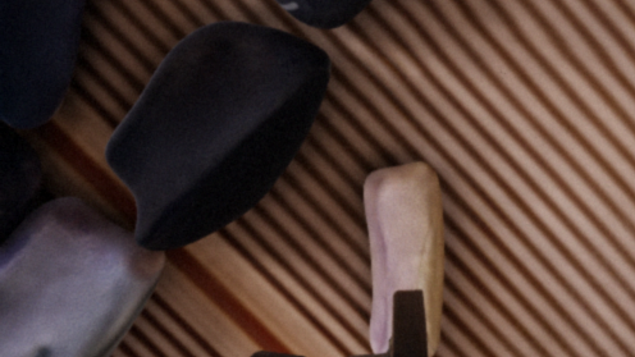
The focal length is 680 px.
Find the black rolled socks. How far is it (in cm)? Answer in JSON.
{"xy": [174, 155], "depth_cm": 21.1}
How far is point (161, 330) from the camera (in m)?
0.27
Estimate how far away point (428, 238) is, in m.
0.23
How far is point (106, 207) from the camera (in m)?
0.26
